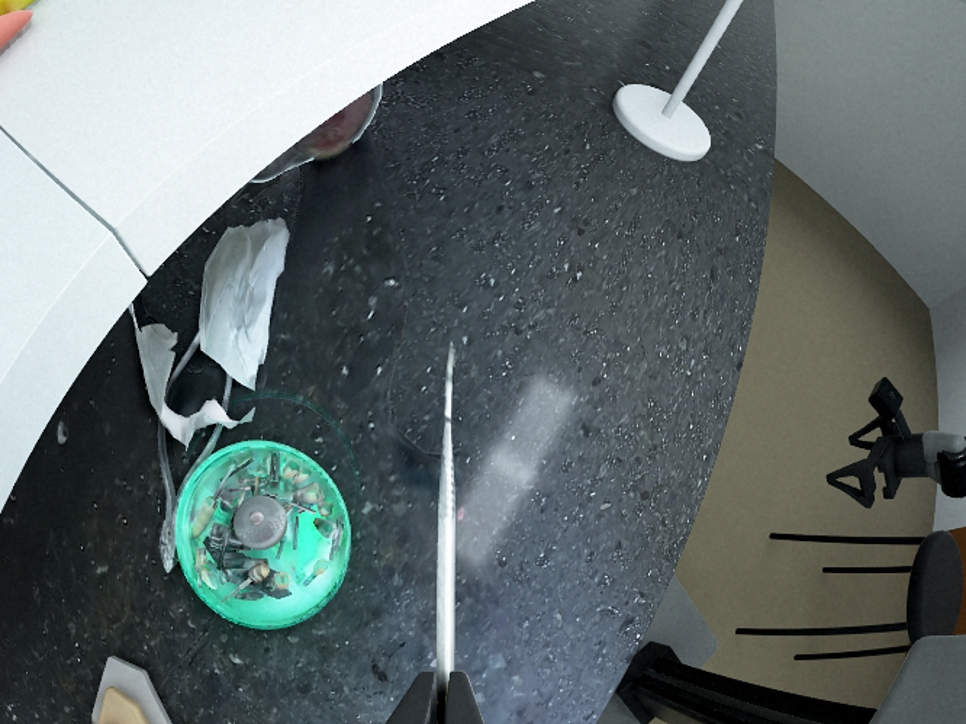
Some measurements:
**Is the crumpled white tissue seen at (x=245, y=273) located at the right of the gripper, in this picture? Answer yes or no.**
No

**Is the round green tray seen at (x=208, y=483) located at the right of the gripper, in this picture? Answer yes or no.**
No

**Is the dental model located at the right of the gripper, in this picture? Answer yes or no.**
No

**Is the grey polishing wheel seen at (x=263, y=521) located at the right of the gripper, in this picture? Answer yes or no.**
No

**How far ahead, along the approach direction, is the grey polishing wheel seen at (x=263, y=521) from the gripper fingers?**
Close to 142 millimeters.

**How far to go forward till I'm level with the round green tray?**
163 millimeters ahead.

**what's the forward distance to the crumpled white tissue seen at (x=245, y=273) from the fingertips along the gripper's pointing direction**
The crumpled white tissue seen at (x=245, y=273) is 242 millimeters ahead.

